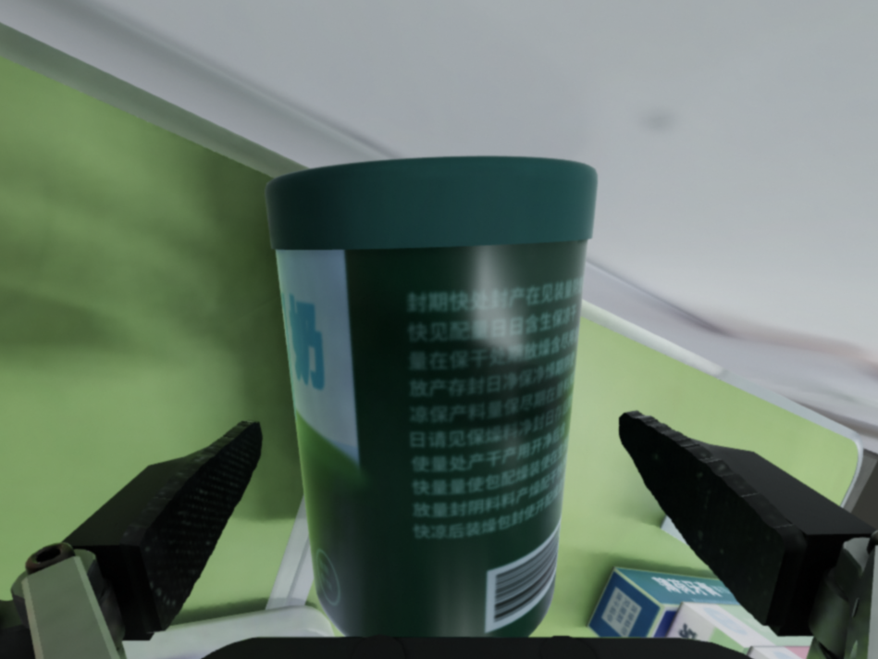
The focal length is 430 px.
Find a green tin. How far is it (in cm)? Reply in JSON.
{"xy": [421, 337], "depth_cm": 10.9}
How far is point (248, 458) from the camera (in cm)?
11.4
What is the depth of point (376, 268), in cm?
10.5
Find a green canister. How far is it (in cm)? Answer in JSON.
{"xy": [450, 211], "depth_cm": 9.8}
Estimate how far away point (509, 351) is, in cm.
11.3
